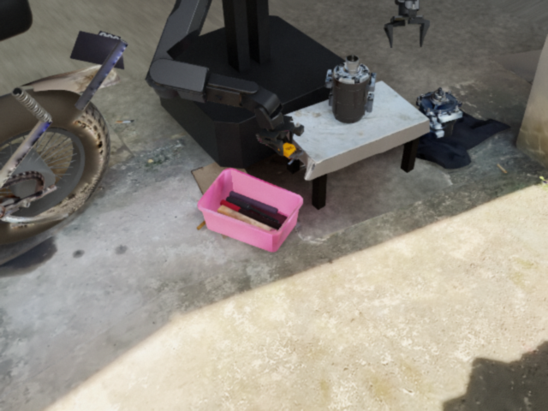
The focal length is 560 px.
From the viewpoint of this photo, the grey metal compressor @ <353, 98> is 6.0 ft away.
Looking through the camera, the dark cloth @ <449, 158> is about 6.8 ft away.
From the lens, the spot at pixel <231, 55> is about 7.0 ft away.
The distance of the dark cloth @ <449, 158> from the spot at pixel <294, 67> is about 2.2 ft.
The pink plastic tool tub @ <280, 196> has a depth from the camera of 6.2 ft.
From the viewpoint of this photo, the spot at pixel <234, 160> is 6.7 ft away.
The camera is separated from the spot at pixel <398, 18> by 6.3 ft.
